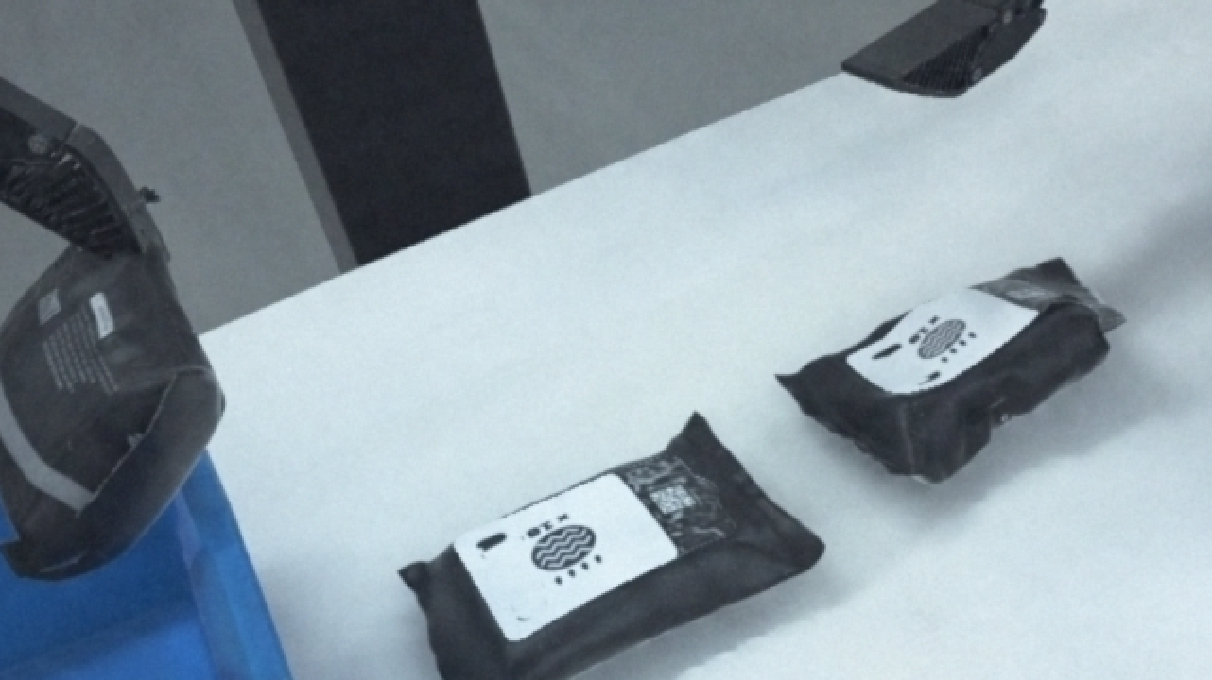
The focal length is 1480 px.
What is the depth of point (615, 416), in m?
0.615
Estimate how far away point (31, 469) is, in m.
0.391
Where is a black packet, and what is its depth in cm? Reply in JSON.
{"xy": [957, 378], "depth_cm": 54.4}
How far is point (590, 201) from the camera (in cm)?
74.0
